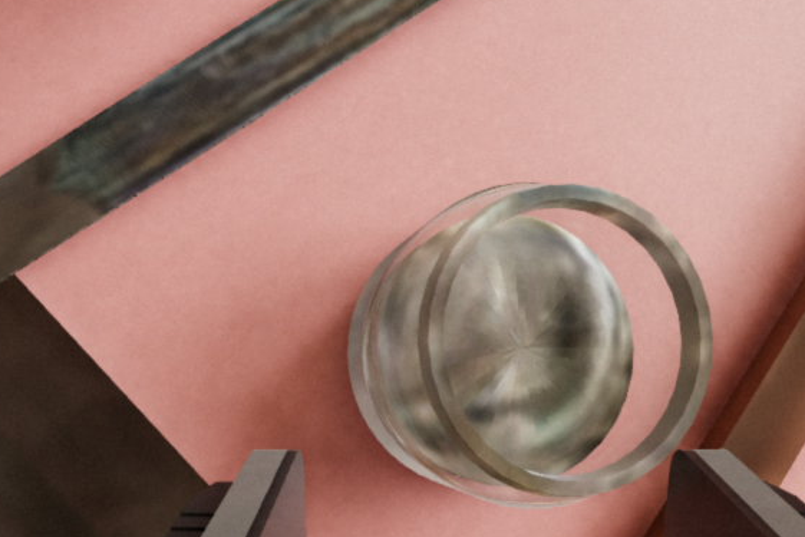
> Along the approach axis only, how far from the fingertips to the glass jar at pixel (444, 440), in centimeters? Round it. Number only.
5
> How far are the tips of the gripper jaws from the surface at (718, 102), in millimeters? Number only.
191
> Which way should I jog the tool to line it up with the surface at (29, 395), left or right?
left
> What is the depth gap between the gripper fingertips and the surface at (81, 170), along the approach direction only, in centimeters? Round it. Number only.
9
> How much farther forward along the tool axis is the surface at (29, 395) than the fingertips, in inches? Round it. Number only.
6
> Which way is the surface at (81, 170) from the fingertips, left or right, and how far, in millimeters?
left 95
